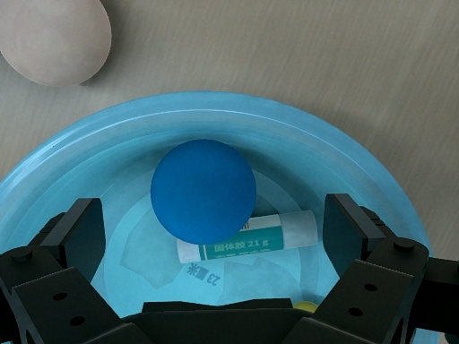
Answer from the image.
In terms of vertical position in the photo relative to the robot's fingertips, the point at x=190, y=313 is further down.
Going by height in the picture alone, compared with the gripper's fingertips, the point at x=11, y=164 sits higher.
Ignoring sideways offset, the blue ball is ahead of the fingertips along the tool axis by 6 cm.
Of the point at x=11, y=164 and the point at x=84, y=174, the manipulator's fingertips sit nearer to the point at x=84, y=174.
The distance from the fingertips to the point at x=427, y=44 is 20 cm.
